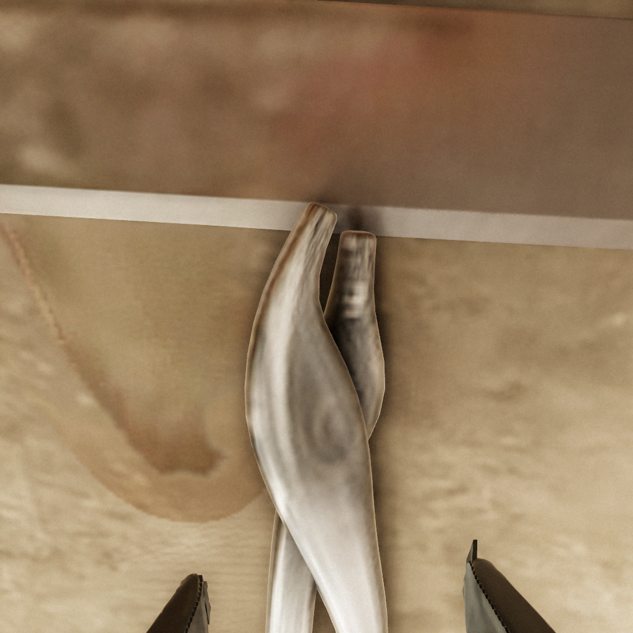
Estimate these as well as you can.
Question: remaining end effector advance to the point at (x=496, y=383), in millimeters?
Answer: Approx. 24 millimeters.

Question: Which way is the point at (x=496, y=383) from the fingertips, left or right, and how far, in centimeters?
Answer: From here, 3.6 centimeters right.

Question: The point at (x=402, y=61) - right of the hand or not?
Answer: yep

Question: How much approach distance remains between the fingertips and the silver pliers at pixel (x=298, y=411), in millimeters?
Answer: 8 millimeters ahead.

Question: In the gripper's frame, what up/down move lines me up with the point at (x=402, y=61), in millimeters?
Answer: The gripper's vertical error to the point at (x=402, y=61), expressed in its own frame, is 96 millimeters up.

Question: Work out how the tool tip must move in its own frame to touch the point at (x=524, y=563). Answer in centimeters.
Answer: It's 4.7 centimeters right, 1.3 centimeters down and 1.5 centimeters forward in the gripper's frame.

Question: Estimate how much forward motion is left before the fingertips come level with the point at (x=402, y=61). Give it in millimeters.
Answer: It's 32 millimeters.

